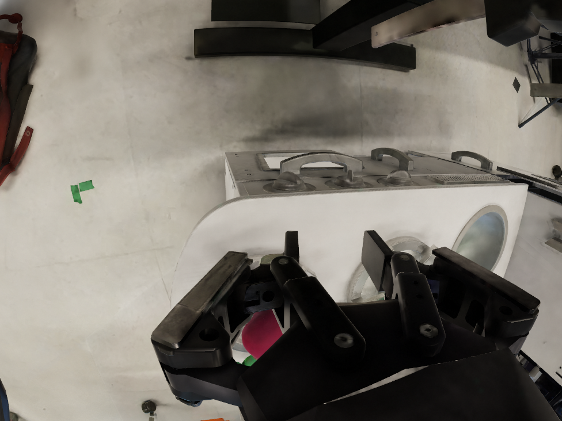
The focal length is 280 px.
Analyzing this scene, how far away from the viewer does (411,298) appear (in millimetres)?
85

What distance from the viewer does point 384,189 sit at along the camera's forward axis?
29.5 centimetres

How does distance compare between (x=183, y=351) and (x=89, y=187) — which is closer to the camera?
(x=183, y=351)

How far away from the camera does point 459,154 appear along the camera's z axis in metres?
0.570

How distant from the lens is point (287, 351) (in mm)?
75

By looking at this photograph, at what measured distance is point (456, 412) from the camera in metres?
0.026

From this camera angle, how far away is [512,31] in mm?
77

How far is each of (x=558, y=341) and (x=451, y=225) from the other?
0.332 meters

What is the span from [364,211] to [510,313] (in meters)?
0.223

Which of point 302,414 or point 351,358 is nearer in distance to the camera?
point 302,414

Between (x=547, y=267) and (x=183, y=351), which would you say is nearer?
(x=183, y=351)

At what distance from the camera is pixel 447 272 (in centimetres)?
10.9

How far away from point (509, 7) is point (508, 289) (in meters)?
0.120

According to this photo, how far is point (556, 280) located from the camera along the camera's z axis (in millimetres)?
308

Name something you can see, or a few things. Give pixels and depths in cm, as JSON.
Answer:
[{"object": "toy oven door", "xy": [236, 161], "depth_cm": 48.9}, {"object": "stove knob", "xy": [291, 179], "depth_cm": 30.7}]

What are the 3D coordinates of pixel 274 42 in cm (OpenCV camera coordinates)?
(-1.7, -39.2, 57.8)

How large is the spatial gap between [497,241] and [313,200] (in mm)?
382

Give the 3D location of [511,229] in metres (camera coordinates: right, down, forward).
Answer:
(0.412, 0.032, 0.387)
